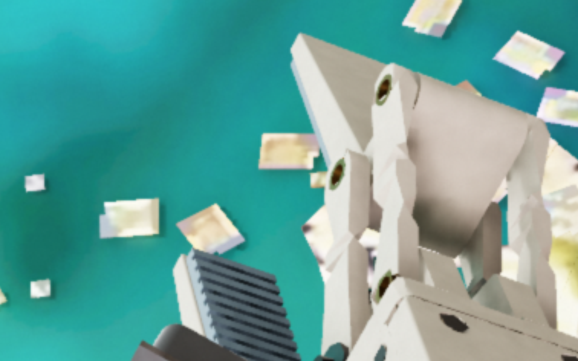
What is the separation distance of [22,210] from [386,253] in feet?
0.81

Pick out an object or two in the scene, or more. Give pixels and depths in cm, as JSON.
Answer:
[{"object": "small notched square", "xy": [522, 60], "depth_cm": 76.1}]

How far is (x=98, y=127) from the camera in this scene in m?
0.76

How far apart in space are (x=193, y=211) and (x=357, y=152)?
0.19 meters

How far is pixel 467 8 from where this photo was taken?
0.78 m

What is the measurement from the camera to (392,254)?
509mm

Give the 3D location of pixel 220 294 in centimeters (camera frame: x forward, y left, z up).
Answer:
(60.5, 1.4, -2.3)

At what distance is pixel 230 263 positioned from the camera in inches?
24.33

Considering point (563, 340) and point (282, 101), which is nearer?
point (563, 340)

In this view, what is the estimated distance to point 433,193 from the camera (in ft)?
1.78

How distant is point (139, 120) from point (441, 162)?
0.762 ft

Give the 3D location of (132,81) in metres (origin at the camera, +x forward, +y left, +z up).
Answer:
(0.770, 0.040, 0.025)

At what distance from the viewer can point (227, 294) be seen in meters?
0.61

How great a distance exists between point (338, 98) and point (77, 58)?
8.52 inches

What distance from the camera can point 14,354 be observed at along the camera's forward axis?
2.346 ft

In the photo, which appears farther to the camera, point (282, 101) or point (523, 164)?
point (282, 101)

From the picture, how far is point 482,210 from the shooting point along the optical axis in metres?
0.55

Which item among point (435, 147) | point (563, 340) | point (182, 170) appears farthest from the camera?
point (182, 170)
